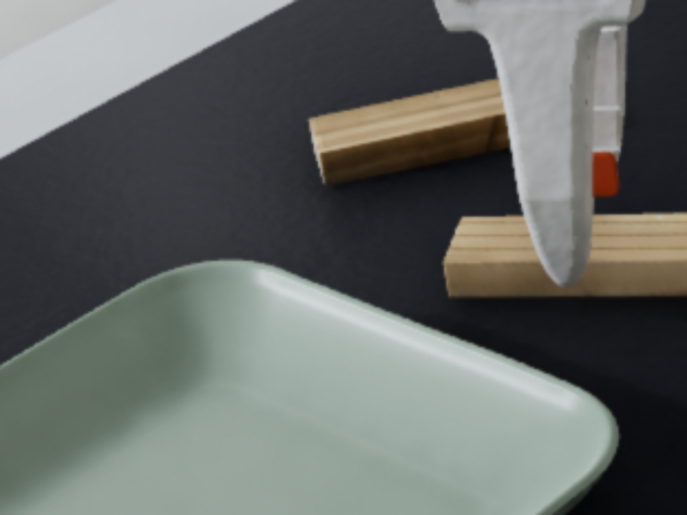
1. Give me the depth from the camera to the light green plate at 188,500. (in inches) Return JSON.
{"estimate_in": 20.0}
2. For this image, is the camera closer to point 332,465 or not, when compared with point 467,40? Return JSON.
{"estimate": true}
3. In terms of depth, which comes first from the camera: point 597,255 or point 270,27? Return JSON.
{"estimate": "point 597,255"}
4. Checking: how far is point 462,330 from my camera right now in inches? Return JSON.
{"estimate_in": 22.0}
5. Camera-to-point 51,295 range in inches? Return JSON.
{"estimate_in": 23.8}
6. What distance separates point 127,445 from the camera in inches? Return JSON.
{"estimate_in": 20.8}
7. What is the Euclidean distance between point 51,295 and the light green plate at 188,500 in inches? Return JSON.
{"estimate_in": 4.4}
